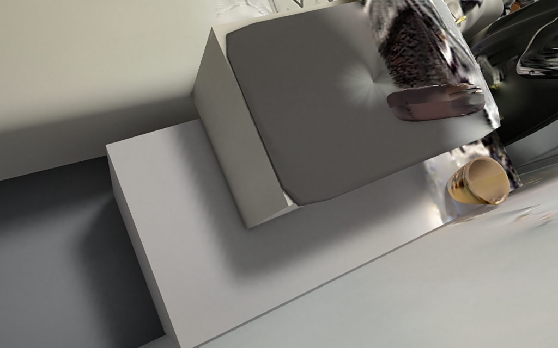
What's the depth to the flat brown slab at pixel (406, 105)? Tell me briefly.
Answer:
It's roughly 72.7 cm from the lens.
For this image, determine the depth of point (490, 101). Tell me briefly.
Answer:
It's roughly 80.2 cm from the lens.
what depth is the dark grey board at pixel (315, 101) at
Tell me briefly.
Answer:
Its depth is about 68.5 cm.
what's the gap in depth from point (359, 33) to point (44, 297)
Tell me briefly.
Answer:
I'd say 36.3 cm.
How long would a straight line from the flat brown slab at pixel (406, 105) to the dark grey board at pixel (315, 101) be? Tell me briefly.
Answer:
I get 15.8 cm.
How far away does point (355, 85) sit from the point where this was shot? Tell me briefly.
Answer:
Looks like 71.6 cm.
dist point (355, 85) to point (64, 86)? Tell me briefly.
Answer:
It's about 50.3 cm.
dist point (42, 66) to point (102, 55)? Tell me briefly.
Answer:
10.1 cm or so.
